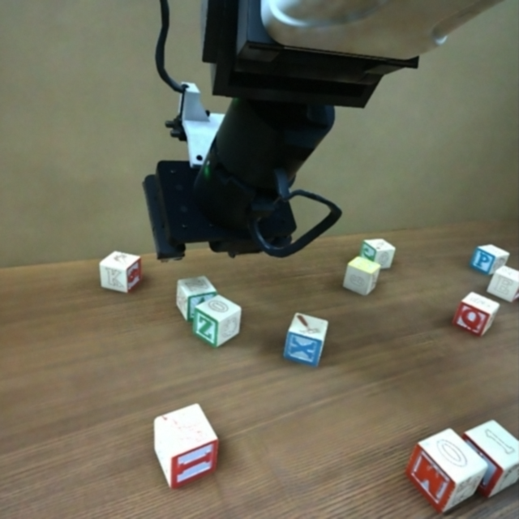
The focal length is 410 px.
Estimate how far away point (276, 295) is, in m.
0.448
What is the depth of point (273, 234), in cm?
31.5
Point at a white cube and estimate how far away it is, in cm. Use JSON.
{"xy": [195, 455], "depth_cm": 23.9}
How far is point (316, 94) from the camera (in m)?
0.199
